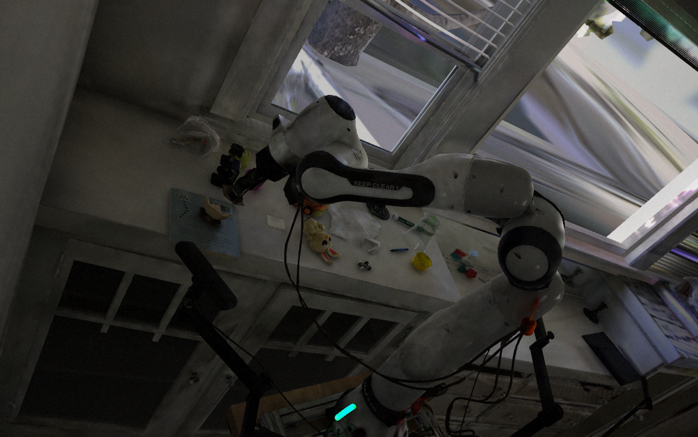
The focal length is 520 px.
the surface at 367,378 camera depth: 1.2 meters.
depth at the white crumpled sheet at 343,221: 1.5 meters.
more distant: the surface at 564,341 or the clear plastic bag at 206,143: The surface at 564,341.
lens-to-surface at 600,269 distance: 2.4 meters.
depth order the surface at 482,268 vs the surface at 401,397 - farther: The surface at 482,268.
